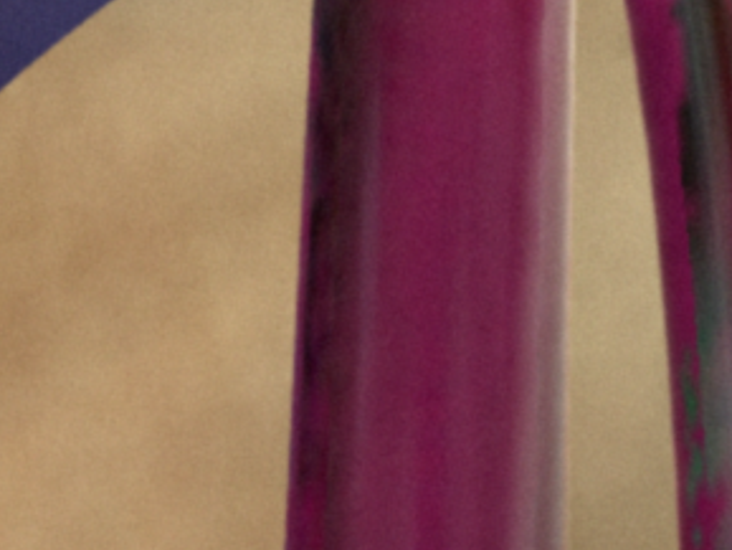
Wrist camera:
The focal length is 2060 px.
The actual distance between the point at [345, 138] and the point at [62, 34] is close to 15 centimeters.
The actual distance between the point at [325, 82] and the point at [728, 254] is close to 10 centimeters.
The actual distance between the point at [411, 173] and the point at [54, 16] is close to 15 centimeters.
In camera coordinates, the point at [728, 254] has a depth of 23 centimeters.
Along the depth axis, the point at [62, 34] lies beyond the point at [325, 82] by 13 centimeters.
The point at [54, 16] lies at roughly 27 centimeters from the camera.
